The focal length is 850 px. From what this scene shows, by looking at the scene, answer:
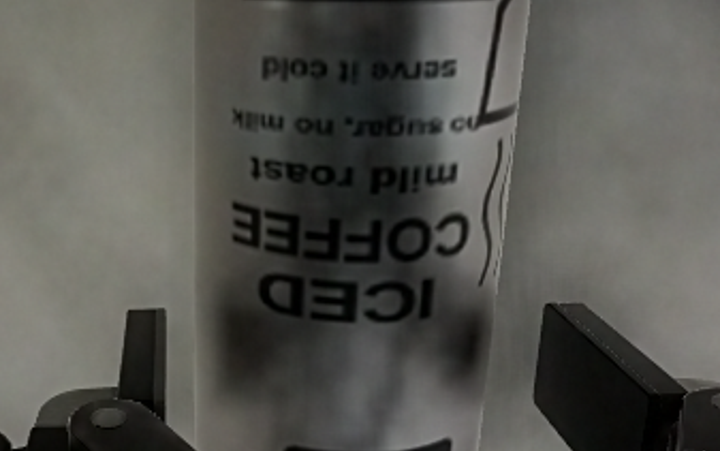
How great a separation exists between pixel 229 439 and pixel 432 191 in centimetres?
5.9

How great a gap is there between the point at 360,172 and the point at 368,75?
1.5 centimetres

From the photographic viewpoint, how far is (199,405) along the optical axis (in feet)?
0.535

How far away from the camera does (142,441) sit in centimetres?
10.6

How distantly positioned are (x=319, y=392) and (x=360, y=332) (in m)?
0.013

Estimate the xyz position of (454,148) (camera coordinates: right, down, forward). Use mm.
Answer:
(14, -12, 136)

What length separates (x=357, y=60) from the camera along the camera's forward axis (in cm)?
12.7

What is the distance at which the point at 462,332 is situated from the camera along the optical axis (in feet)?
0.493

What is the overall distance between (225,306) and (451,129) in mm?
49

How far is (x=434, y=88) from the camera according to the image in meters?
0.131

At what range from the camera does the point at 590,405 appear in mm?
154

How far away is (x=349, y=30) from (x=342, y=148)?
17 mm

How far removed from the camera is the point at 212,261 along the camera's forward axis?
14.8cm

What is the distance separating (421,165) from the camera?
5.29 inches

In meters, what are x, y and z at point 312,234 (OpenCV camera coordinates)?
(-0.008, 0.001, 0.136)

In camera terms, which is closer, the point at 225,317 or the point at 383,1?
the point at 383,1

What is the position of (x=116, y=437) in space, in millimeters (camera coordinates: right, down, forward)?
(-31, 27, 106)

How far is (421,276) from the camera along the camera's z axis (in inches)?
5.54

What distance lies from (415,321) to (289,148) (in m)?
0.035
